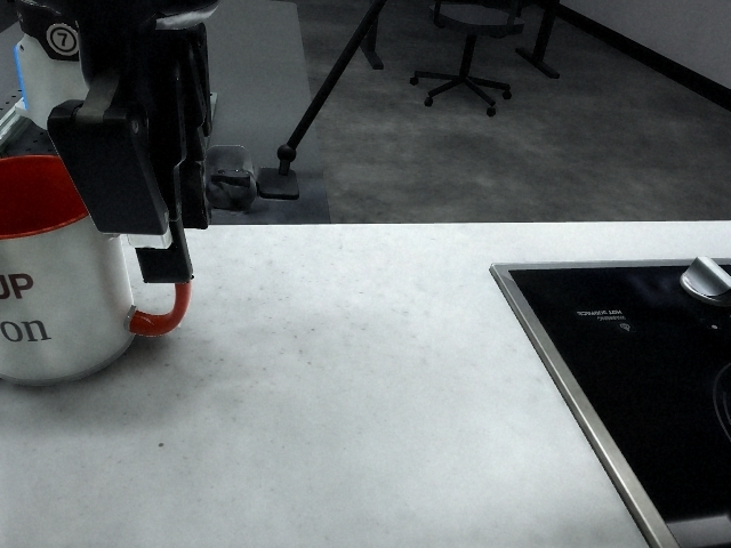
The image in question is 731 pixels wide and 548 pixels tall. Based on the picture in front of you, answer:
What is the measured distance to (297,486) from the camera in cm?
26.7

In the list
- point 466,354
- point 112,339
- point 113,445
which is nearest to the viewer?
point 113,445

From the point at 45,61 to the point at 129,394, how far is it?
51.2cm

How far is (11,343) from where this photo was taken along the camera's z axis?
0.277m

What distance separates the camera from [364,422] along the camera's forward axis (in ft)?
0.988

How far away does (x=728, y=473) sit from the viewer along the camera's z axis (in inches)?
11.50

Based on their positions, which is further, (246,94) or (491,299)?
(246,94)

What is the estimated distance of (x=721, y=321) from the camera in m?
0.398

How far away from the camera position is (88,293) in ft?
0.922

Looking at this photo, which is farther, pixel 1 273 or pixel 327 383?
pixel 327 383

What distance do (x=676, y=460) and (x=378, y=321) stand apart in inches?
7.38

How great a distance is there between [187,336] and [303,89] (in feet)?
2.543

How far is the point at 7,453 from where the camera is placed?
0.868 feet

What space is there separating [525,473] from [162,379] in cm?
20.4

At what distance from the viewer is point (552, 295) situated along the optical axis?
40.2 cm

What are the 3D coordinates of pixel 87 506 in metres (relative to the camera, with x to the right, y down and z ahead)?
(-0.126, 0.105, 0.248)

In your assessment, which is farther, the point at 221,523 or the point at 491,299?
the point at 491,299

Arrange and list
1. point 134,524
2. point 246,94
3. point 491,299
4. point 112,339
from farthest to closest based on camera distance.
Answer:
1. point 246,94
2. point 491,299
3. point 112,339
4. point 134,524

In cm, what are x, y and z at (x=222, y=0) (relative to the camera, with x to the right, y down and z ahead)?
(-39.3, -75.1, 150.8)

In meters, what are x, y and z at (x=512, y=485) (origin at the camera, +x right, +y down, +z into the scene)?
(0.075, 0.108, 0.280)

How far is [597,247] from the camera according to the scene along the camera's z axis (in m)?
0.474

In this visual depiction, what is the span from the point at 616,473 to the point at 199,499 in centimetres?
21.0

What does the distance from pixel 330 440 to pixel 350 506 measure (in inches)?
1.50
